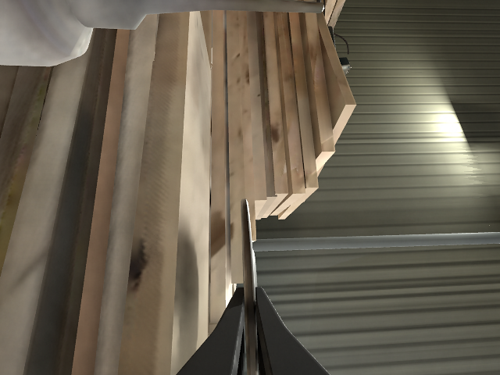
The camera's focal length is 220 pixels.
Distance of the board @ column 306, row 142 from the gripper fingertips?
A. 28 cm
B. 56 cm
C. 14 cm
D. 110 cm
A

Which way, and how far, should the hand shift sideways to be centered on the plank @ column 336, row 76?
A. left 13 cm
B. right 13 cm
B

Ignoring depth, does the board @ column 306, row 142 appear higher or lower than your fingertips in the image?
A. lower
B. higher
B

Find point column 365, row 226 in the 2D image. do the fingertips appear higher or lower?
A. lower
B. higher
A

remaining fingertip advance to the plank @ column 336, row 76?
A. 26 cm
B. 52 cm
A

